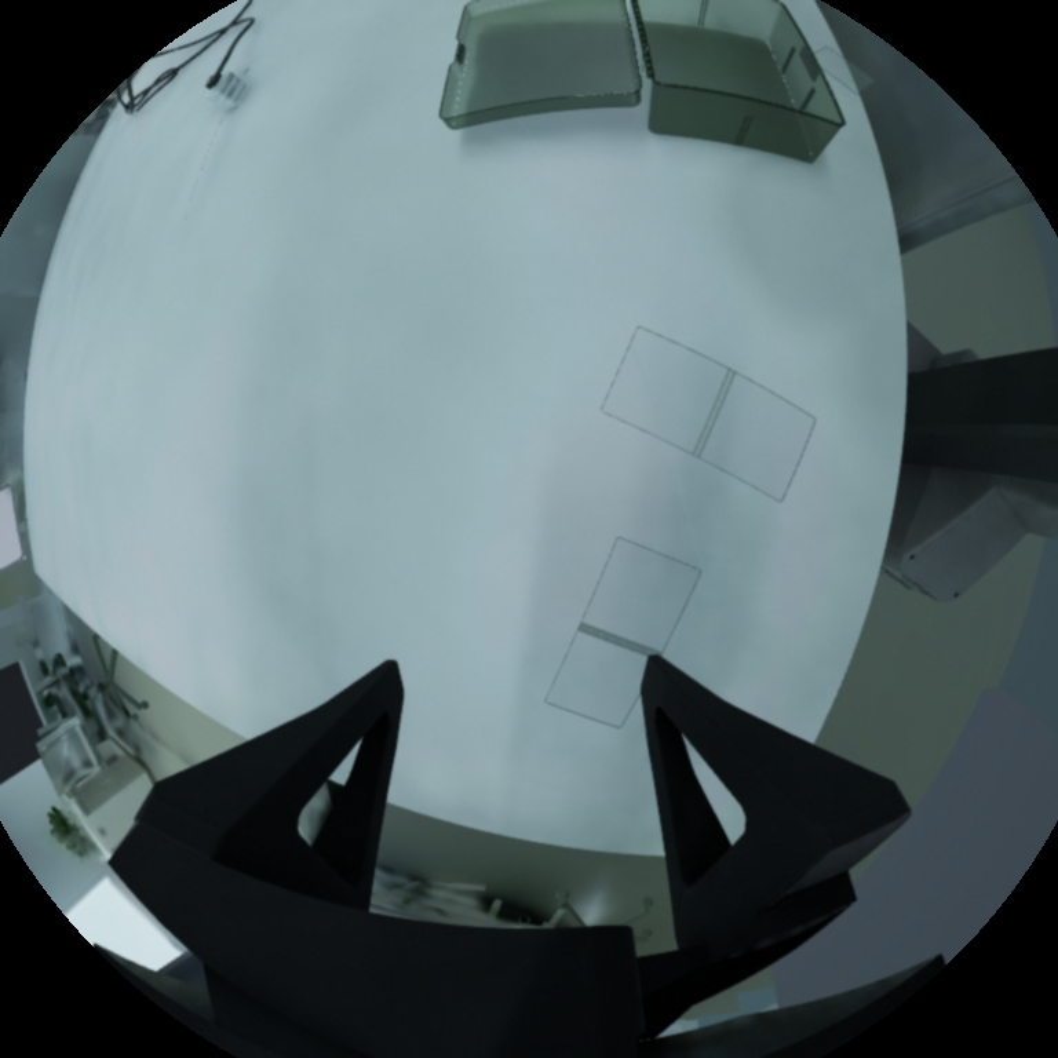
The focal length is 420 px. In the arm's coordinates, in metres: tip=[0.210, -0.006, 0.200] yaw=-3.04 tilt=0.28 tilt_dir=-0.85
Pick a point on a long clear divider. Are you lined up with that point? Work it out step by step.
Long clear divider: pixel (653, 608)
Where the gripper would land: (559, 565)
Gap right in the image ≈ 0.053 m
Gap up in the image ≈ -0.021 m
Image right, in the arm's axes = (cos(yaw), sin(yaw)) = (cos(-3.04), sin(-3.04)) = (-0.995, -0.101)
Image up, in the arm's axes = (-sin(yaw), cos(yaw)) = (0.101, -0.995)
Move = gap right · image right + gap up · image up = 0.053 · (-0.995, -0.101) + (-0.021) · (0.101, -0.995) = (-0.055, 0.016) m
New position = tip + move = (0.210, -0.006) + (-0.055, 0.016) = (0.155, 0.010) m
Length of the move = √((-0.055)² + 0.016²) = 0.057 m
Lined up (within 0.02 m)? 0.057 ≥ 0.02, so no
